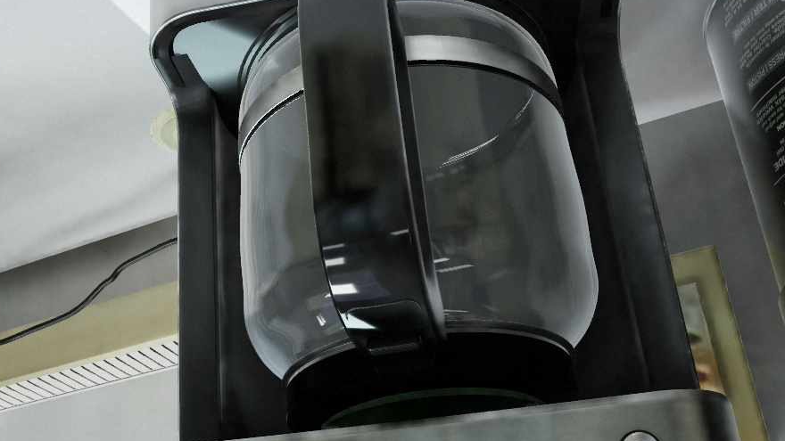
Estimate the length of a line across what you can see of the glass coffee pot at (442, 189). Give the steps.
Physical span ≈ 13.5 cm
Edges: (241, 207), (575, 169)
Apparent span = √((575 − 241)² + (207 − 169)²) = 336 px
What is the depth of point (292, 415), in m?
0.367
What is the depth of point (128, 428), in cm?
88.3
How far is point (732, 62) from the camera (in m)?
0.455
